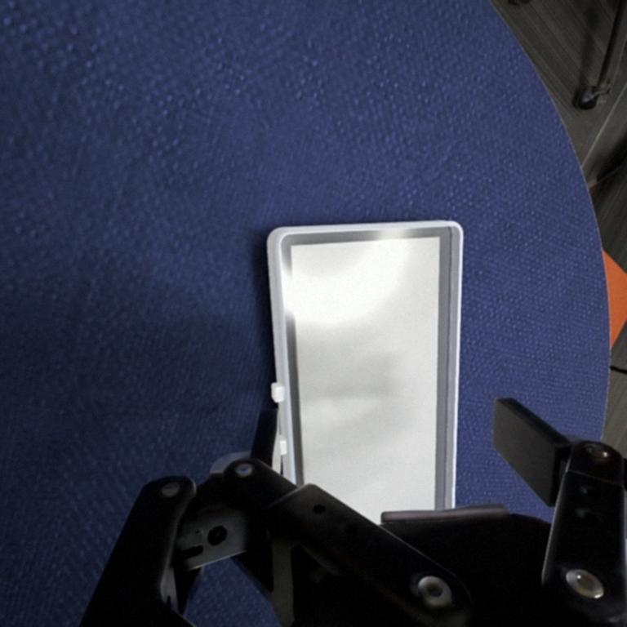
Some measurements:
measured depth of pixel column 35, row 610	17 cm.
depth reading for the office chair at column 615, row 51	108 cm.
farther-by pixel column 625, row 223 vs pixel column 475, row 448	112 cm.
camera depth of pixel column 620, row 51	108 cm.
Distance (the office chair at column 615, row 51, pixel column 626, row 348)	103 cm.
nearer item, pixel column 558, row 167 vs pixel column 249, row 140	Pixel column 249, row 140.
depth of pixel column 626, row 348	149 cm.
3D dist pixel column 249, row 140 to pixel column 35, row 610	23 cm.
